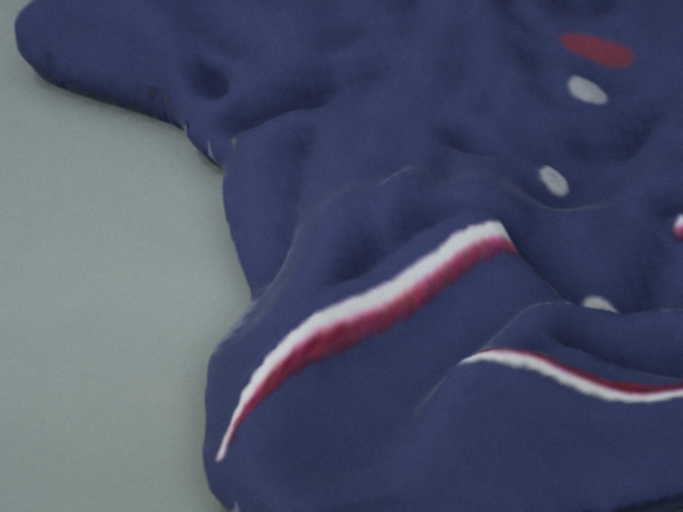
| the point at x=42, y=296 z distance from camera | 74.2 cm |
| the point at x=69, y=236 z distance from camera | 76.4 cm |
| the point at x=670, y=73 z distance from camera | 77.6 cm |
| the point at x=30, y=260 z distance from camera | 75.5 cm |
| the point at x=552, y=318 z distance from camera | 68.7 cm |
